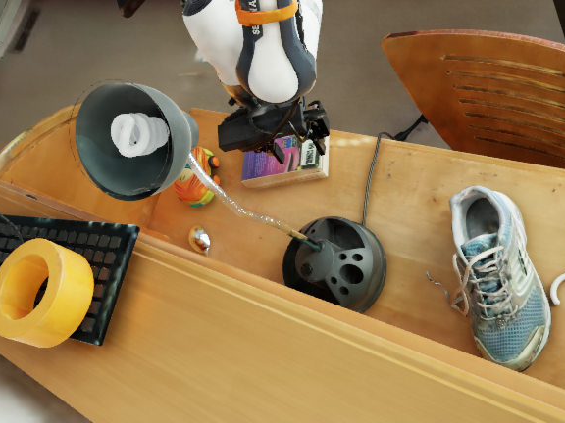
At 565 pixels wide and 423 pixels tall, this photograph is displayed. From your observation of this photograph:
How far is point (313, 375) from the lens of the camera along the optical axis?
0.55 meters

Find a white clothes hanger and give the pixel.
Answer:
(554, 286)

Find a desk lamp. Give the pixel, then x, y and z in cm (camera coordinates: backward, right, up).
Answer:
[349,274], at (-98.3, 10.5, -9.9)

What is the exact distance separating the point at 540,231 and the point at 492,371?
0.43m

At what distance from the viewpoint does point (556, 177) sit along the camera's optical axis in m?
0.91

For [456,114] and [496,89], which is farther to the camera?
[456,114]

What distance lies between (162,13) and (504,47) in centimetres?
203.2

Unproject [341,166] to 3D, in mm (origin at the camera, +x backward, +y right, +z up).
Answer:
(-1107, 105, 79)

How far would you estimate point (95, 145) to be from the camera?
71.5cm

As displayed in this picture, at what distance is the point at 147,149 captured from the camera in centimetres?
68.5

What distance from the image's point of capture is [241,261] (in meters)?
1.16

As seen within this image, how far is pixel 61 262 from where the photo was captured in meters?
0.67

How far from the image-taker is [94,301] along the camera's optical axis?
69.2cm

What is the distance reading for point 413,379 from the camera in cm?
50.7

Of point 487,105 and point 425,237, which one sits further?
point 487,105

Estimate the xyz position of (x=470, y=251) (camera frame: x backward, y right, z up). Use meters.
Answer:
(-0.838, 0.248, -0.053)

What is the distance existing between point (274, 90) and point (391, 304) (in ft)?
1.35

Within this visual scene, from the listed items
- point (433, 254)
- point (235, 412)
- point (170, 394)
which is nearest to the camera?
point (235, 412)

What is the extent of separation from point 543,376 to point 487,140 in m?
0.53
